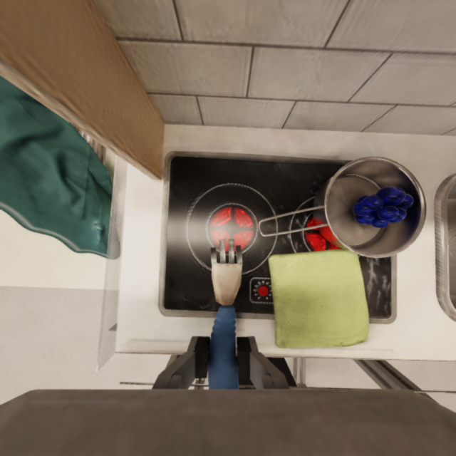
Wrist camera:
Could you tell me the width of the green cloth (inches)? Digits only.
4.1

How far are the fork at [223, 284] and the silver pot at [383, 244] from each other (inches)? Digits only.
7.1

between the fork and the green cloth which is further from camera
green cloth

